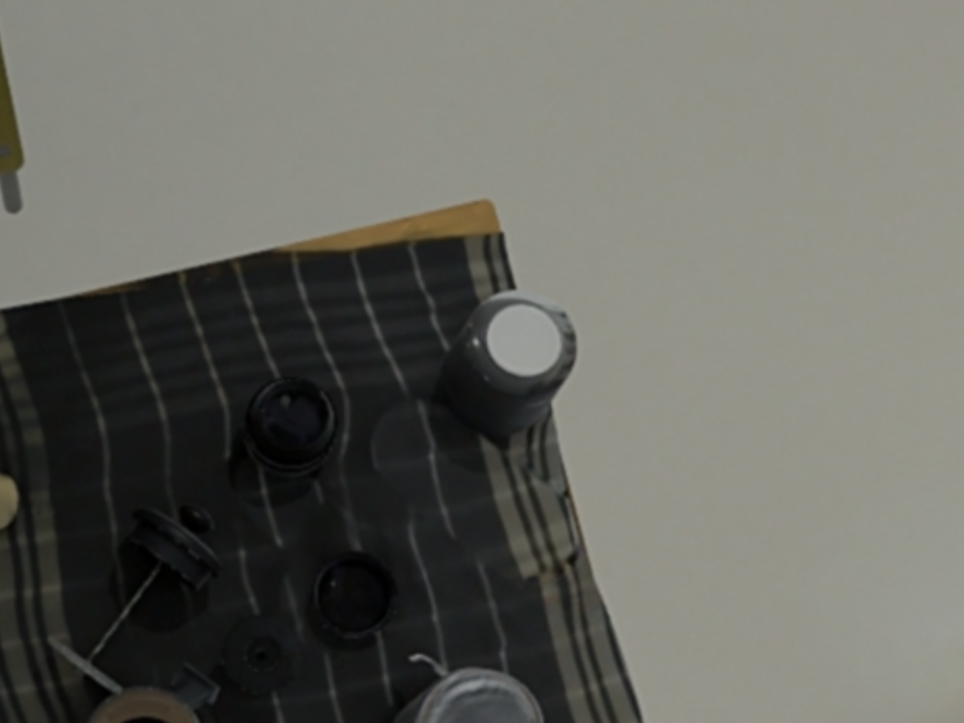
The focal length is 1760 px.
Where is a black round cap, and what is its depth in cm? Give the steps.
Location: (345, 581)
Endpoints: (311, 594), (398, 594)
Size in pixels = 398 − 311 = 87 px
Physical size ≈ 6.0 cm
Depth = focal length × physical size / size in pixels = 1760 × 6.0 / 87 = 121.4 cm
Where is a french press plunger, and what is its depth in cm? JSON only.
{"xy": [162, 541], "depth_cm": 115.6}
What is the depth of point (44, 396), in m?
1.24
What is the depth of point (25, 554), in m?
1.21
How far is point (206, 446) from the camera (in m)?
1.24
